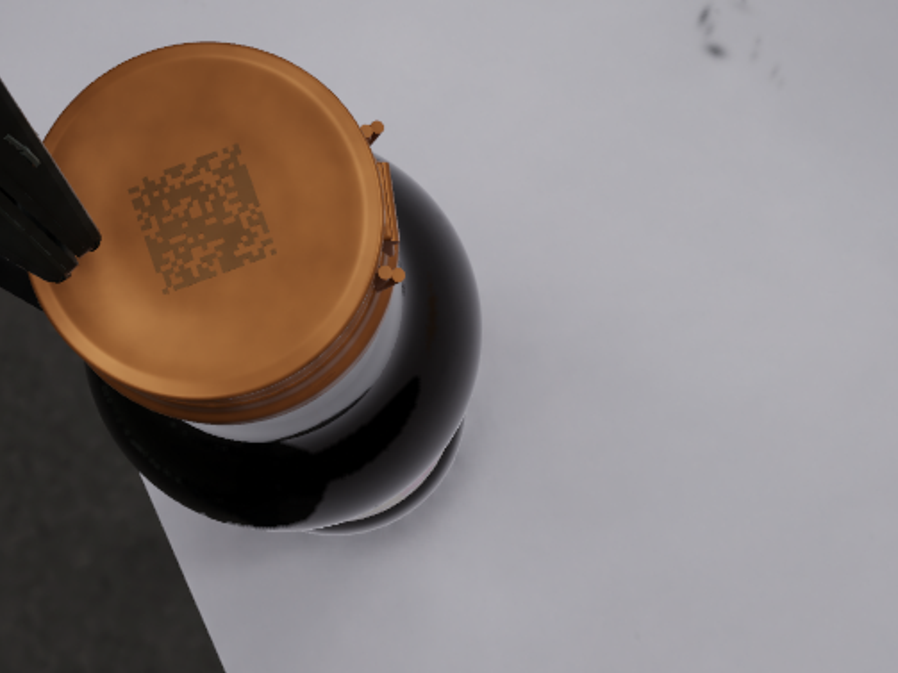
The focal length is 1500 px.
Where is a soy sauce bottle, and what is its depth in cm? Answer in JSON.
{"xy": [268, 402], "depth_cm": 17.1}
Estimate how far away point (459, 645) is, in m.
0.38
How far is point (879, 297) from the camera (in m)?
0.38
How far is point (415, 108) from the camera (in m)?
0.40
